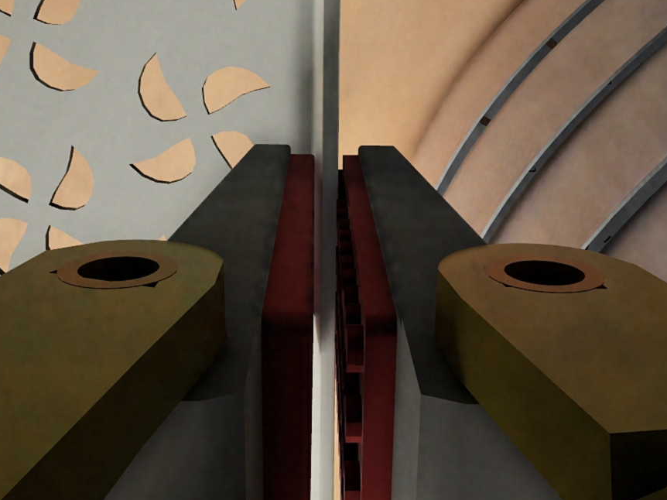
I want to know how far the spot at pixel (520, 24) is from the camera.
Around 31.3 cm.

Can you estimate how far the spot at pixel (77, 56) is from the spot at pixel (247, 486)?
approx 8.2 cm

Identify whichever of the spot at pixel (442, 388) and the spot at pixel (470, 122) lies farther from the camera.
The spot at pixel (470, 122), I'd say.

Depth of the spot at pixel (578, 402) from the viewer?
2.9 cm or so.

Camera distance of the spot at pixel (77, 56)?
Roughly 10.9 cm.

